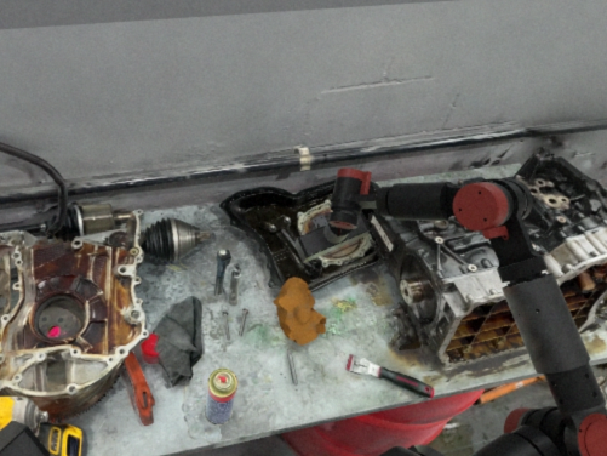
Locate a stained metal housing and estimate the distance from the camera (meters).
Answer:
(108, 300), 1.171 meters

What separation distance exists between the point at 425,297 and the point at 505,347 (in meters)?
0.246

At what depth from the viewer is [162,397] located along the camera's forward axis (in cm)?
121.8

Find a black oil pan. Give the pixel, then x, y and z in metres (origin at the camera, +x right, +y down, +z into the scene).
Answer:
(248,204), at (-0.142, -0.061, 1.515)

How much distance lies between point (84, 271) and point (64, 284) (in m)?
0.047

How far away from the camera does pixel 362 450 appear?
1809mm

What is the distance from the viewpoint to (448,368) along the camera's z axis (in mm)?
1358

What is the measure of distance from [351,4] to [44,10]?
1.908 feet

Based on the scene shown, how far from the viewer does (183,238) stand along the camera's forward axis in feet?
4.404

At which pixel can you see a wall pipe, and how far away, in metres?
(361, 152), 1.486 metres

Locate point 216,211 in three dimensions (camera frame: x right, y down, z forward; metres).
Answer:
(-0.226, -0.042, 1.509)

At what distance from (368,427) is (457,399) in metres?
0.281

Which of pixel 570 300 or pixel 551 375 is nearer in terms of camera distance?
pixel 551 375

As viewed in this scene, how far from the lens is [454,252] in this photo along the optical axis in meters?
1.266

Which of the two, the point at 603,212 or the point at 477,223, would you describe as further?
the point at 603,212

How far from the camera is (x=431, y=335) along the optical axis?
4.260 ft

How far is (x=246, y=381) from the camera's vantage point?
1270 millimetres

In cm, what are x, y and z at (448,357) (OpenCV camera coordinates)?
(30.2, 26.9, 131.2)

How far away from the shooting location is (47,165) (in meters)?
1.199

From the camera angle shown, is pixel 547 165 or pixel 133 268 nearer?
pixel 133 268
